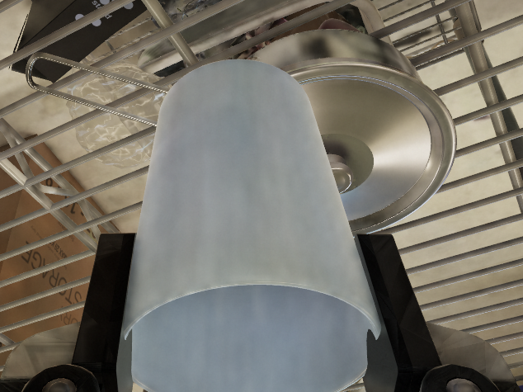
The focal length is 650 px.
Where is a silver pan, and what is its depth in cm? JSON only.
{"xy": [305, 49], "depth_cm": 23.9}
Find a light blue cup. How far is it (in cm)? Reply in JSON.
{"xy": [235, 225], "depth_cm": 11.2}
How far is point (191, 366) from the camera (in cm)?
14.1
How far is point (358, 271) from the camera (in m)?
0.117
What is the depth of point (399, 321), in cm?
11.3
